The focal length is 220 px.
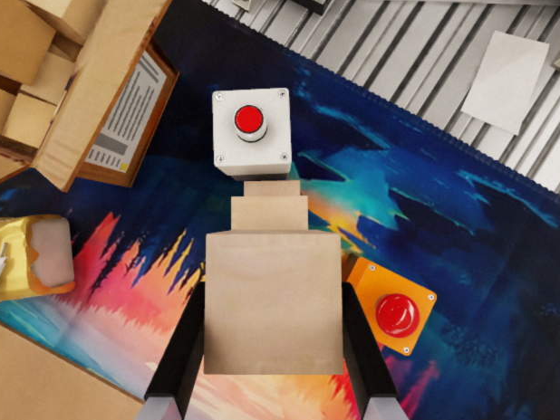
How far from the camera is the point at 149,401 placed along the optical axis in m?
0.064

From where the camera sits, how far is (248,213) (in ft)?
0.535

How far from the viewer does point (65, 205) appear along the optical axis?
28.3 cm

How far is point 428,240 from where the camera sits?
277mm

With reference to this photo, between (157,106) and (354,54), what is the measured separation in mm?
273

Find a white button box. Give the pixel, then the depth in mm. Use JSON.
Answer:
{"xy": [266, 136], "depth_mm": 199}

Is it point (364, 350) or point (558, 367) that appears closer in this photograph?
point (364, 350)

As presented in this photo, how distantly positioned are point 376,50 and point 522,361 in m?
0.435

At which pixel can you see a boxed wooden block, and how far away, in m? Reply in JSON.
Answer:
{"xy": [35, 122], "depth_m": 0.176}

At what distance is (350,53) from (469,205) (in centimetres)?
25.5

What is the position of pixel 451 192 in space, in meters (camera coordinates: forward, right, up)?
(0.279, 0.220, 0.023)

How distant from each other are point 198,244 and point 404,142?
299 millimetres

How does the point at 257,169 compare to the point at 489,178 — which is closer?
the point at 257,169

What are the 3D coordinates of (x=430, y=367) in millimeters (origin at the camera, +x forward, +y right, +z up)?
(272, 187, -196)

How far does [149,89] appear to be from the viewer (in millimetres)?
248

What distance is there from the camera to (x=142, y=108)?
250 mm

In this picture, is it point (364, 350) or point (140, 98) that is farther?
point (140, 98)

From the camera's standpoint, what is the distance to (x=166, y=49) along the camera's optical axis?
29.0cm

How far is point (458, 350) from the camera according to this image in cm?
27.2

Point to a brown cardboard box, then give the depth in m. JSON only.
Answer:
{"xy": [92, 147], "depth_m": 0.211}
